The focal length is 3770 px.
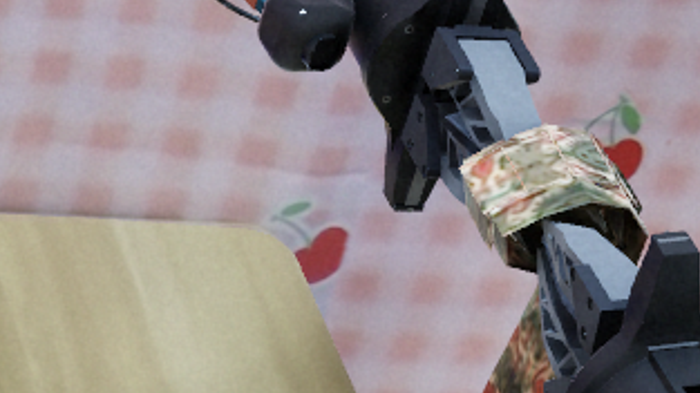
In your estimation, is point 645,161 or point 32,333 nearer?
point 32,333

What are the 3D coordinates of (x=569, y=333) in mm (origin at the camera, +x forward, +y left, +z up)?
(1544, -90, -56)

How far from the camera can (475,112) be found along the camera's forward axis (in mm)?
1634

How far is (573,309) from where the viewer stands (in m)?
1.53

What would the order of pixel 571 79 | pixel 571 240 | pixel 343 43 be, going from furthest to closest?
pixel 571 79 > pixel 343 43 > pixel 571 240

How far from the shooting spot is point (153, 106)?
2.19 m

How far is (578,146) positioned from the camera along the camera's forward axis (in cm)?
159.7

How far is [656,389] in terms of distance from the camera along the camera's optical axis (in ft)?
4.79

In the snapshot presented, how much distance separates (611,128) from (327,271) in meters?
0.19

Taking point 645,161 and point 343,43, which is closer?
point 343,43

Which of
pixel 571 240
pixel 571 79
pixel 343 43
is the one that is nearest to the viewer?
pixel 571 240

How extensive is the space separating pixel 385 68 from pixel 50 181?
0.57 metres

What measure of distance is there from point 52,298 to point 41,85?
122mm

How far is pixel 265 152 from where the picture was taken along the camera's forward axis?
222.9 cm

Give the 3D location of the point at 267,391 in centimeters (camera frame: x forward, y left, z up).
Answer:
(213.0, 4.7, -11.0)

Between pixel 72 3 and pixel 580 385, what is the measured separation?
724 millimetres

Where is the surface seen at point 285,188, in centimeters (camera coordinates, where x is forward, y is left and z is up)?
(224.8, 3.9, 0.5)

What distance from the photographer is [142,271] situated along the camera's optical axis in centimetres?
219.3

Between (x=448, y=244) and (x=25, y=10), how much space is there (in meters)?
0.34

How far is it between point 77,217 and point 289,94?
145mm

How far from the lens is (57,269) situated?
2.17 metres

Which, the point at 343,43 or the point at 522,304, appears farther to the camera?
the point at 522,304

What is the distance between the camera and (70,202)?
2.21m
